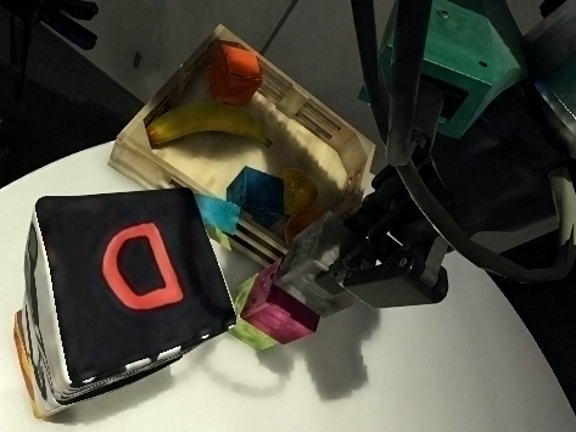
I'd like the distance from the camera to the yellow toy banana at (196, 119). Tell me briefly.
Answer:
50.4cm from the camera.
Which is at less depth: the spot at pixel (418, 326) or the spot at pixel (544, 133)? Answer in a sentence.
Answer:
It's the spot at pixel (544, 133).
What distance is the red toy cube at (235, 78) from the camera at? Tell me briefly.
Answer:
Depth: 56.1cm.
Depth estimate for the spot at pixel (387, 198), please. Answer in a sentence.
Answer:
Its depth is about 28.9cm.
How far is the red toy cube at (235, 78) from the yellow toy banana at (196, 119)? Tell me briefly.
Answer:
approx 9.8cm
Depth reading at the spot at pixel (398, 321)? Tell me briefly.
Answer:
About 58.5cm.
